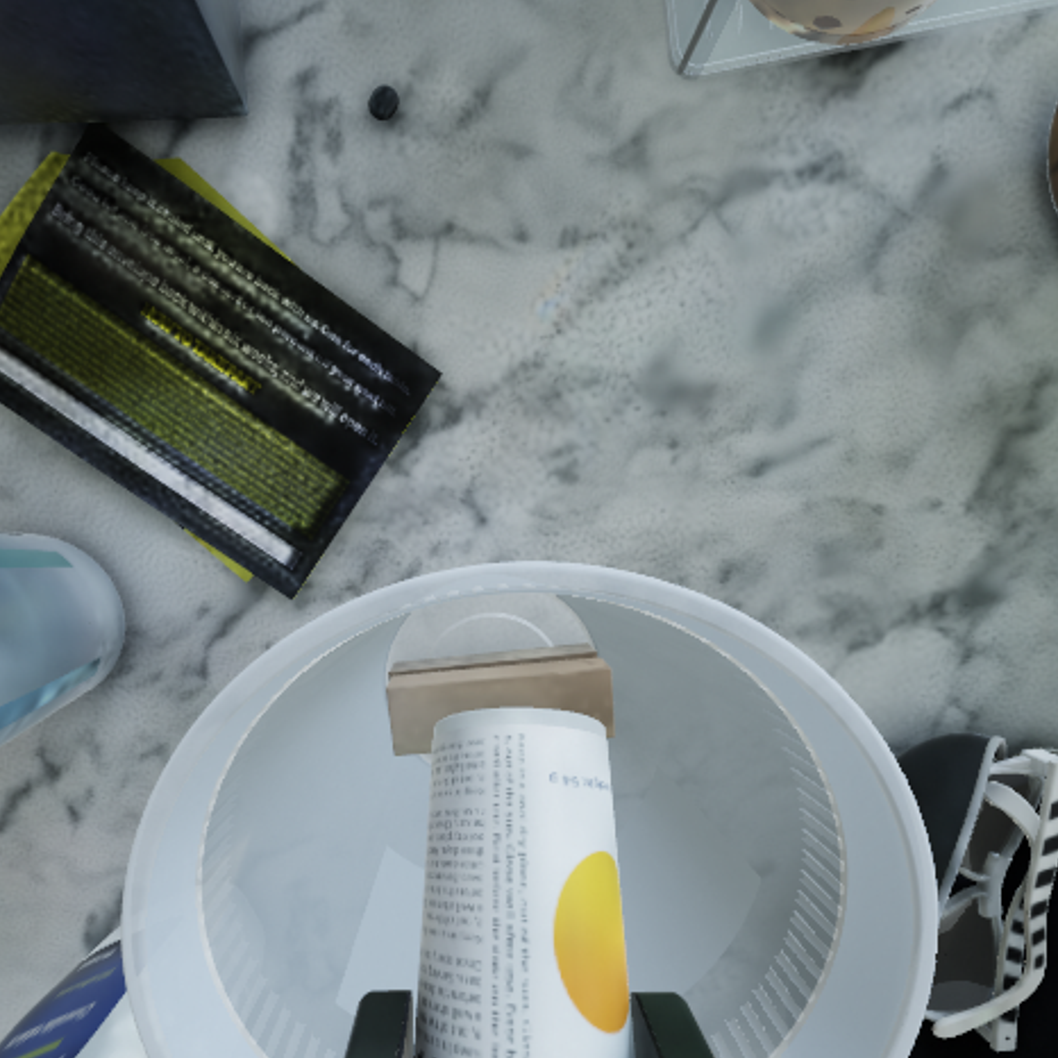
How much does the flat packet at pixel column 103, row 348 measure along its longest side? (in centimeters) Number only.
14.3

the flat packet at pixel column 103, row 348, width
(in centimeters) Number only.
10.1

